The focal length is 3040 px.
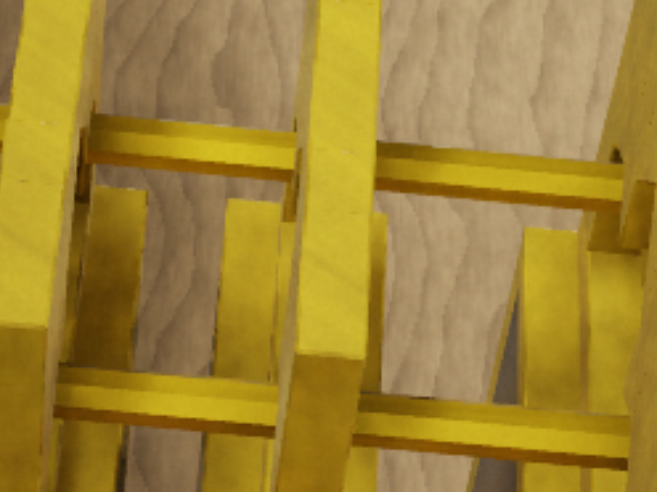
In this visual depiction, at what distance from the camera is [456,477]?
0.438 m

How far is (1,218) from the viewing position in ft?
0.854

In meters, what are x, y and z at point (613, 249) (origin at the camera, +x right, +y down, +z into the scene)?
(0.031, 0.000, 0.329)

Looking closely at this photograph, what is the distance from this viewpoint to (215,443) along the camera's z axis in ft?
1.037

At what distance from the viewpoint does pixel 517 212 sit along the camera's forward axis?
471mm

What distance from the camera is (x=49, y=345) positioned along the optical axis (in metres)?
0.260

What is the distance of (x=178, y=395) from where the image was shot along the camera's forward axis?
0.933ft

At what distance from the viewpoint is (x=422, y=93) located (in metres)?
0.485

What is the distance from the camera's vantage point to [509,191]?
30.7cm

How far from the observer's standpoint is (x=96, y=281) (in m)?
0.328

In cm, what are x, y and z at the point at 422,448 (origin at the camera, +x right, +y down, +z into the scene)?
(0.9, 1.9, 28.7)
